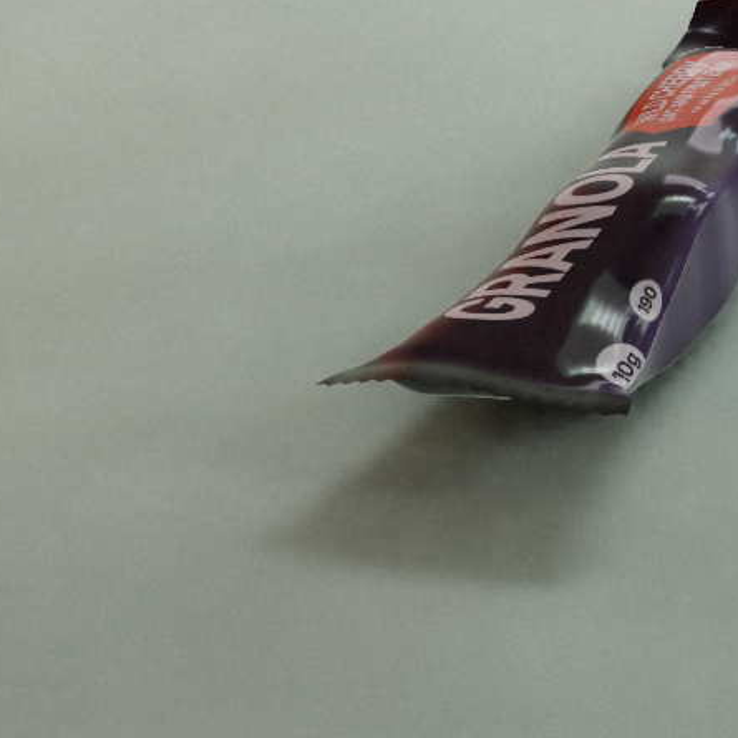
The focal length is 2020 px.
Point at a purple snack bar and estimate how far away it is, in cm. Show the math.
Pixel: (642, 277)
Edges: (586, 169), (725, 304)
Apparent size = √((725 − 586)² + (304 − 169)²) = 194 px
Actual size ≈ 3.3 cm
Distance from the camera = focal length × actual size ÷ apparent size = 2020 × 3.3 ÷ 194 = 34.4 cm
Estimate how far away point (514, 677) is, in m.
0.28
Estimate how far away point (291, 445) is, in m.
0.33
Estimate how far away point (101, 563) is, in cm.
31.5
